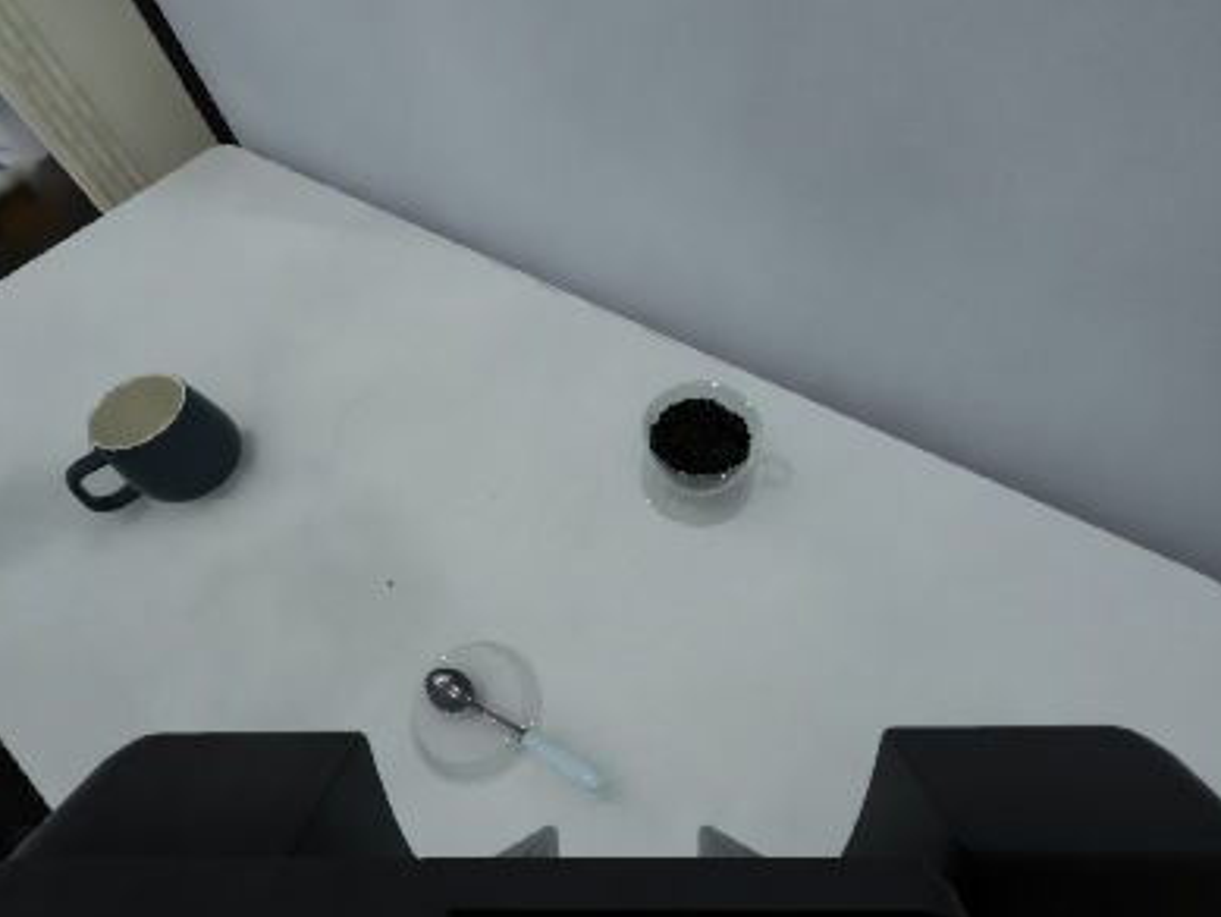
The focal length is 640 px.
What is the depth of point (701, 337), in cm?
63.7
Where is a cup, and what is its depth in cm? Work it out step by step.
Position in the image: (180, 450)
Edge pixels: (143, 374), (159, 502)
Apparent span = √((159 - 143)² + (502 - 374)²) = 129 px
Real span ≈ 11.0 cm
Depth = focal length · real span / apparent span = 640 · 11.0 / 129 = 54.6 cm
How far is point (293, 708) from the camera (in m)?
0.455
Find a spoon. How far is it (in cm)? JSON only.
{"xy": [437, 683], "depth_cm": 45.1}
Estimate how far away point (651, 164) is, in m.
0.518
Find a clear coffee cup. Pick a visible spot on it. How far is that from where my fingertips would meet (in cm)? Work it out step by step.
Where the fingertips would meet: at (628, 842), depth ≈ 14.1 cm
Clear coffee cup: at (685, 494), depth ≈ 46.8 cm
Ahead = object depth - fingertip depth = 46.8 - 14.1 = 32.7 cm
Right of the fingertips ≈ 5.9 cm
Down from the fingertips ≈ -4.8 cm
Distance = √(ahead² + right² + down²) = √(32.7² + 5.9² + (-4.8)²) = 33.6 cm
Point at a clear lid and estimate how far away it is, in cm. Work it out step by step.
Position in the image: (469, 748)
Edge pixels: (408, 714), (543, 714)
Apparent span = 543 - 408 = 135 px
Real span ≈ 8.9 cm
Depth = focal length · real span / apparent span = 640 · 8.9 / 135 = 42.2 cm
